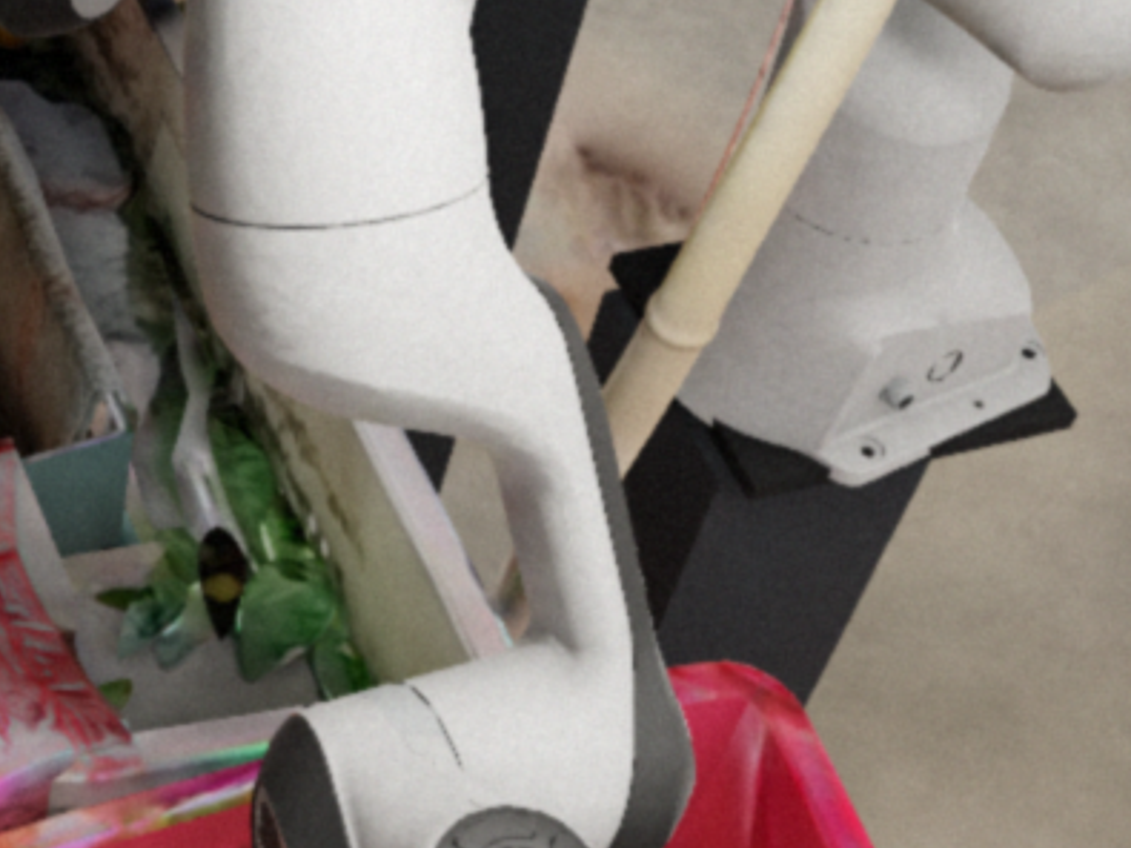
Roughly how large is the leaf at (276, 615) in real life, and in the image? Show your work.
True size ≈ 4.9 cm
Edge pixels: (241, 615), (334, 615)
Apparent size = 334 - 241 = 93 px
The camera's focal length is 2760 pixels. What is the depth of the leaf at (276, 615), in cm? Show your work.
Distance from the camera = focal length × true size / apparent size = 2760 × 4.9 / 93 = 145.4 cm
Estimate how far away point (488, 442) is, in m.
1.042
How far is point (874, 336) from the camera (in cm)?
138.0
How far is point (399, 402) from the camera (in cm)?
100.2
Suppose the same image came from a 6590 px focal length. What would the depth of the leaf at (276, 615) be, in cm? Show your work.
Distance from the camera = focal length × true size / apparent size = 6590 × 4.9 / 93 = 347.2 cm
